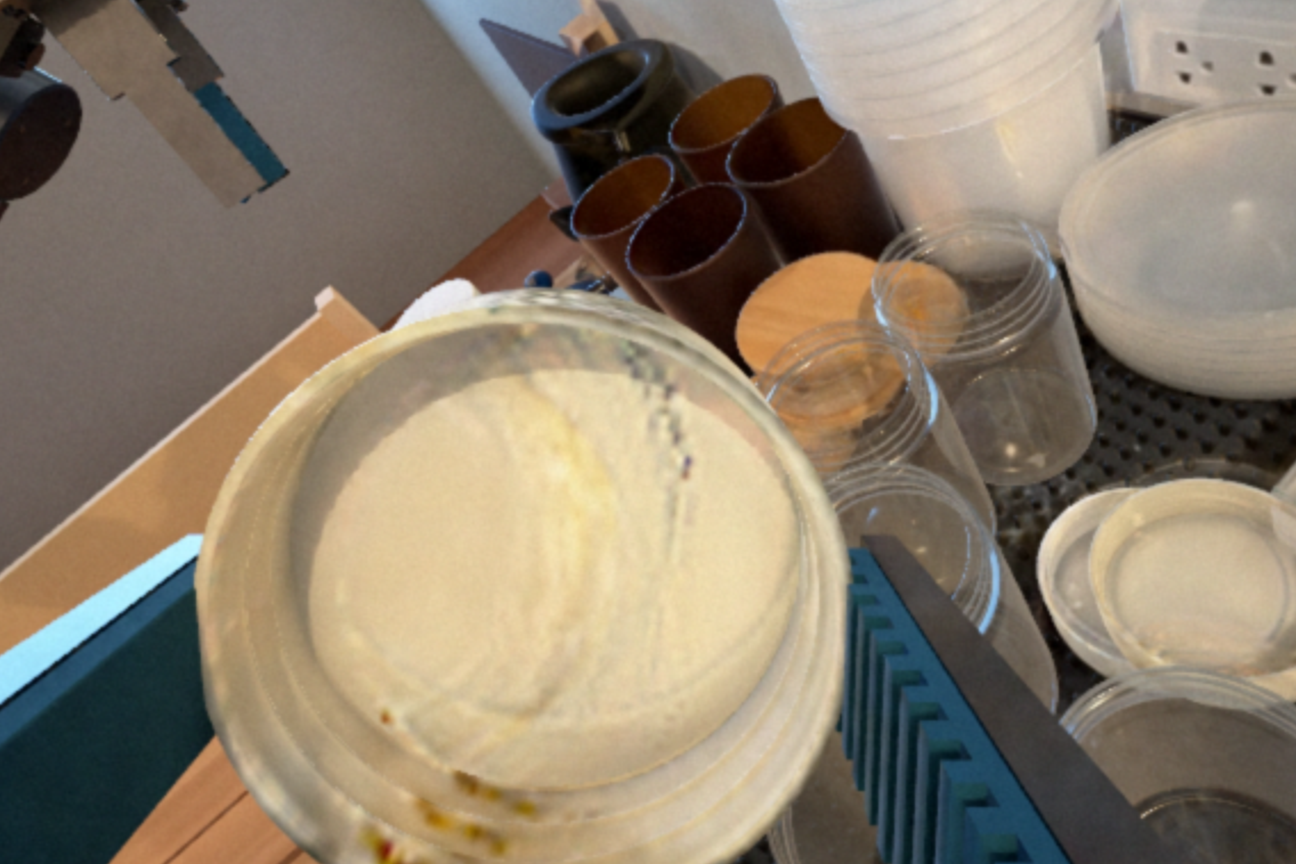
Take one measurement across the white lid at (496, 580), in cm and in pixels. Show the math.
True size: about 6.1 cm
Endpoints: (193, 580), (853, 580)
Size in pixels = 853 - 193 = 660 px
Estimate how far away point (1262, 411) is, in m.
0.30
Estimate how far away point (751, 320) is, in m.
0.38
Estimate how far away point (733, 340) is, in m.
0.42
